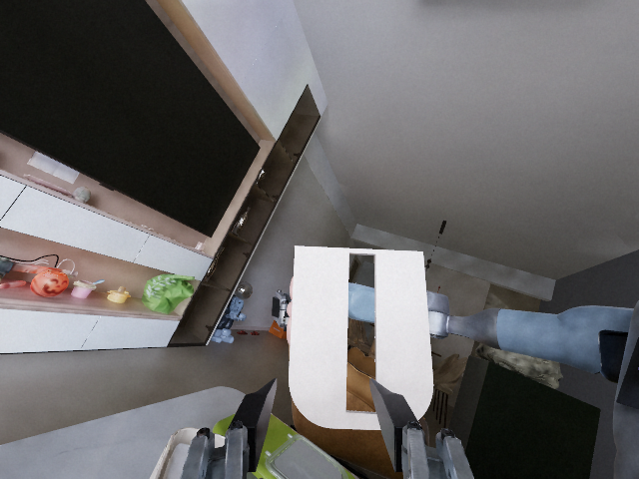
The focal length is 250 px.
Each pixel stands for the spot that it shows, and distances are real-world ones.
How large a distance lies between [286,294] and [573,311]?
1.721 ft

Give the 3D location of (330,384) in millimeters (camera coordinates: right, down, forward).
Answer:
(9, 113, 196)

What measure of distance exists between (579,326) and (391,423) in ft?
1.733

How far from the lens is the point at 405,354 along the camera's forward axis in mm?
200

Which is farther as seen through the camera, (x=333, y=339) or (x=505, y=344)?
(x=505, y=344)

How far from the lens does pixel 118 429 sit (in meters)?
0.527

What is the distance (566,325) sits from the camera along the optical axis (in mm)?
451

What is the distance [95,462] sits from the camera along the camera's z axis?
1.447ft

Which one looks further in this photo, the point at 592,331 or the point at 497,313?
the point at 497,313

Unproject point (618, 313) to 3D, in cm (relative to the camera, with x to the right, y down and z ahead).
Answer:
(49.2, 12.2, 41.2)

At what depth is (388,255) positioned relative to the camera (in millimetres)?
220

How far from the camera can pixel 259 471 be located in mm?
549

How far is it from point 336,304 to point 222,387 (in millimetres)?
881

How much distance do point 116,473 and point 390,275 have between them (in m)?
0.605

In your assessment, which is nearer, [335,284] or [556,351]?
[335,284]

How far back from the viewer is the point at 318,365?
19.9 cm

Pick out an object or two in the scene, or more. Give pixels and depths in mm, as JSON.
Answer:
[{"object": "slotted plate", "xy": [309, 366], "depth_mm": 199}]

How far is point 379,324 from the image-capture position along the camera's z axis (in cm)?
20.6
